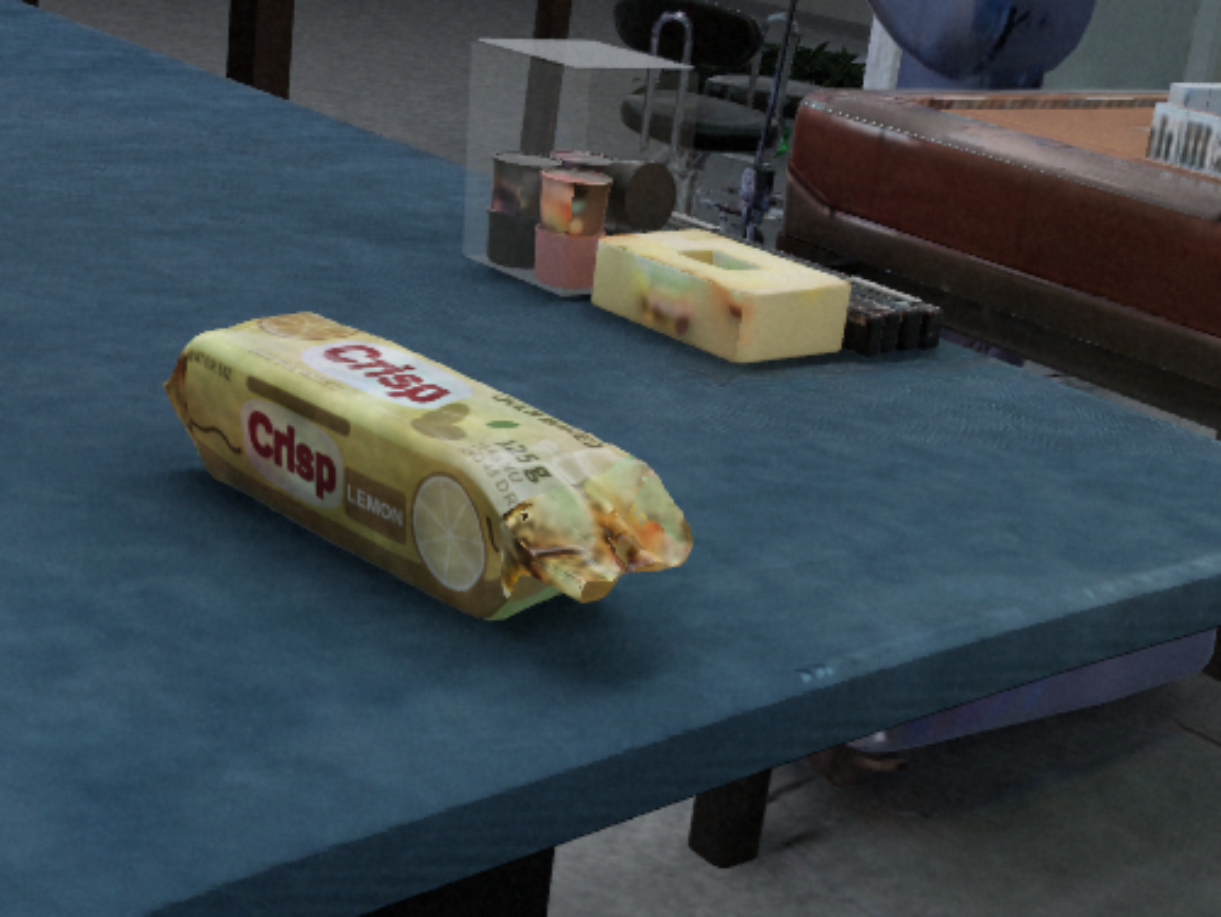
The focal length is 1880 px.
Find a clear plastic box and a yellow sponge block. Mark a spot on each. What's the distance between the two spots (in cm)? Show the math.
Clear plastic box: at (538, 132), depth ~ 92.0 cm
Yellow sponge block: at (730, 280), depth ~ 86.1 cm
Offset across the image ~ 12.0 cm
Depth offset = 92.0 - 86.1 = 5.9 cm
Distance = sqrt(offset across the image**2 + depth offset**2) = sqrt(12.0**2 + 5.9**2) = 13.4 cm
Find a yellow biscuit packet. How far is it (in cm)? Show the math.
Location: (263, 400)
Edges: (379, 567), (469, 377)
Size in pixels = sqrt((469 - 379)**2 + (567 - 377)**2) = 210 px
True size ~ 6.9 cm
Depth = focal length * true size / size in pixels = 1880 * 6.9 / 210 = 61.8 cm
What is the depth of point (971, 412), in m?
0.830
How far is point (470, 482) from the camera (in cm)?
54.3
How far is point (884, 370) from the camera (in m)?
0.877
